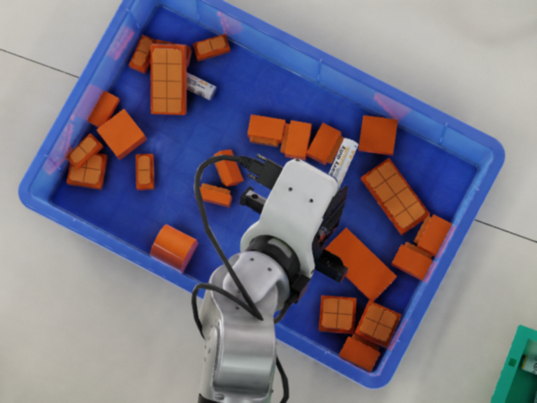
| the small orange brick at (147, 184) depth estimate | 1.68 meters |
| the square orange brick at (342, 313) width estimate | 0.03 meters |
| the long orange brick at (163, 98) depth value | 1.68 meters |
| length (the long orange brick at (163, 98)) | 0.06 meters |
